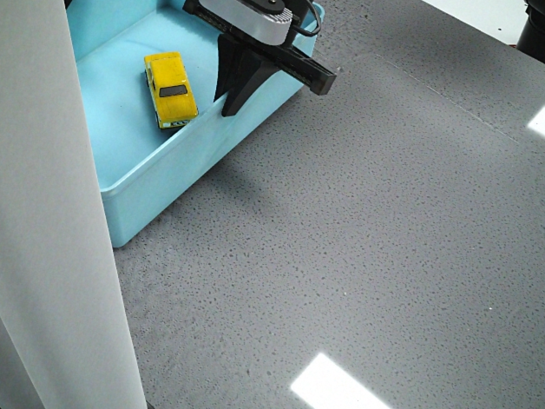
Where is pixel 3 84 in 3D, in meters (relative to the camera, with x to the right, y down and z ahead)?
(-0.080, -0.035, 0.193)

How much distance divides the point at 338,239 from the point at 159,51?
1.040ft

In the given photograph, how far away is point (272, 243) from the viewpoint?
2.024 feet

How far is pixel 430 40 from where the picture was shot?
830 mm

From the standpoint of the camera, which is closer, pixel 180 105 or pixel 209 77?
pixel 180 105

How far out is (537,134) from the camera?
73.8 cm

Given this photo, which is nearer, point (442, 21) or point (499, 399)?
point (499, 399)

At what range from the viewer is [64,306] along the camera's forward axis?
0.932ft

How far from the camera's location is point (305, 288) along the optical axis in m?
0.59

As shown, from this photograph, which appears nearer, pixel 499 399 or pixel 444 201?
pixel 499 399

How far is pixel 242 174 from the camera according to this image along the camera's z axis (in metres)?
0.67

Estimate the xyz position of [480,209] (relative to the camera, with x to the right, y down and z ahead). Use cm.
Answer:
(21.1, 0.5, 66.2)

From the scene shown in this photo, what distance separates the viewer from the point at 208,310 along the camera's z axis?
56.8 cm

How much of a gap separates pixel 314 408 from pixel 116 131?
0.35 metres

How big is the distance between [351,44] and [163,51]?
23.2cm

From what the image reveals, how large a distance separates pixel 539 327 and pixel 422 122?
26.3cm

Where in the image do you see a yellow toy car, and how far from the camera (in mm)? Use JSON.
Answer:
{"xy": [168, 115], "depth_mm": 665}

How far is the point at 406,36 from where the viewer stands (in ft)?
2.72
